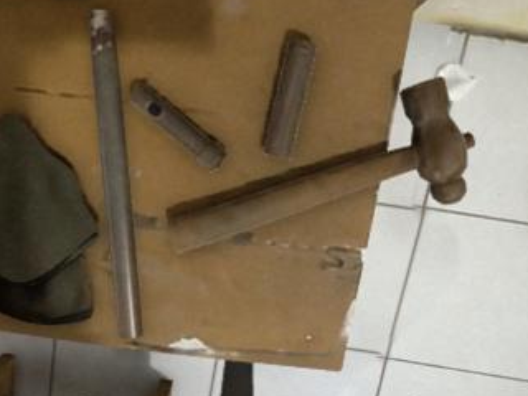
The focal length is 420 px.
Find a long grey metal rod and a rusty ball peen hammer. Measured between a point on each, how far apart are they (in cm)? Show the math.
Long grey metal rod: pixel (108, 55), depth ≈ 28.4 cm
Rusty ball peen hammer: pixel (443, 147), depth ≈ 26.7 cm
Offset in the image plane ≈ 22.8 cm
Depth offset = 28.4 - 26.7 = 1.7 cm
Distance = √(offset in the image plane² + depth offset²) = √(22.8² + 1.7²) = 22.9 cm
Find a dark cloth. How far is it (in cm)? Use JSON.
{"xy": [20, 188], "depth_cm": 28.8}
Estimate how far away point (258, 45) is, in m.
0.285
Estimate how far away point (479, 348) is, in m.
0.792
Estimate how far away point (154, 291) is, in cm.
32.2
